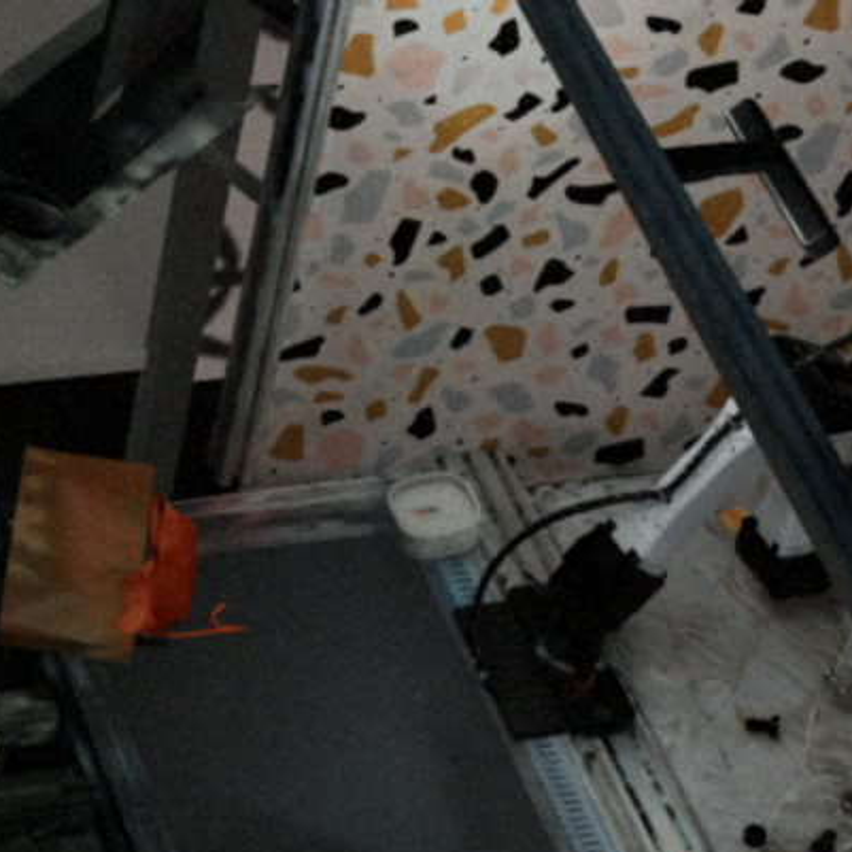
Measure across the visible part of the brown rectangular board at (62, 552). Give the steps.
Physical size ≈ 13.4 cm
Opposite edges: (11, 545), (142, 565)
Size in pixels = √((142 - 11)² + (565 - 545)²) = 133 px
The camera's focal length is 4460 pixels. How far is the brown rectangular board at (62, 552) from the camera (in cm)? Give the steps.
Depth = focal length × physical size / size in pixels = 4460 × 13.4 / 133 = 449.4 cm
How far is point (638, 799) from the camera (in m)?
4.402
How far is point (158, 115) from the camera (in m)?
4.437
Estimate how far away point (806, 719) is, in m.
4.513
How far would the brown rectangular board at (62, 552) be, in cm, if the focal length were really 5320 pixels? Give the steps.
Depth = focal length × physical size / size in pixels = 5320 × 13.4 / 133 = 536.0 cm
